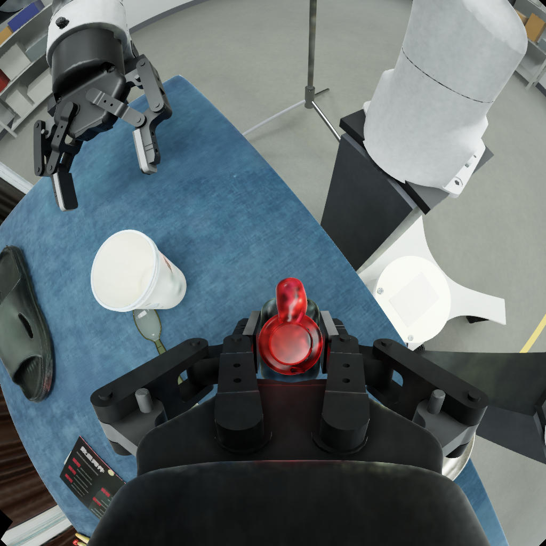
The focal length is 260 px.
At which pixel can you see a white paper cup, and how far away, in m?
(163, 285), 0.218 m

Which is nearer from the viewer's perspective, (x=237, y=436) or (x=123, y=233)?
(x=237, y=436)

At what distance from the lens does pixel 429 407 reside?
0.068 metres

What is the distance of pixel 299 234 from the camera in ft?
0.932

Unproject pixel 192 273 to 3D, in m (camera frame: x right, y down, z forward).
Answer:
(-0.089, 0.001, 0.281)

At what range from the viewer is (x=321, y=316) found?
0.471ft

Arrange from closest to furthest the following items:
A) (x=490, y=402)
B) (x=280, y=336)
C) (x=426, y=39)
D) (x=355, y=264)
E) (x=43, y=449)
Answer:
(x=280, y=336) < (x=426, y=39) < (x=43, y=449) < (x=490, y=402) < (x=355, y=264)

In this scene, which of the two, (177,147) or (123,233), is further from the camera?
(177,147)

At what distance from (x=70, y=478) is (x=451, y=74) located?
655 mm

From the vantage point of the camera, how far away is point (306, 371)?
127mm

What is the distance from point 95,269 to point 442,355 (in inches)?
32.90

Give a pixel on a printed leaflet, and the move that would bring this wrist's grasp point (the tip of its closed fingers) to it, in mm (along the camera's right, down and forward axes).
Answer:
(87, 477), offset (-267, 250, 67)

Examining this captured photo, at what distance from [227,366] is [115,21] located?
0.301 m

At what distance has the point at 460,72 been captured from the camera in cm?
13.1

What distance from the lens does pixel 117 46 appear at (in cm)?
14.8

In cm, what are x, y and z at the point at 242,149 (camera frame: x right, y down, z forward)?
(-4.0, -16.4, 31.9)

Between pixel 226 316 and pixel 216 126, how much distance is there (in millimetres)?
267

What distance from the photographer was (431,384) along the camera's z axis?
2.88 inches

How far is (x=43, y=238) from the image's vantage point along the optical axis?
315mm
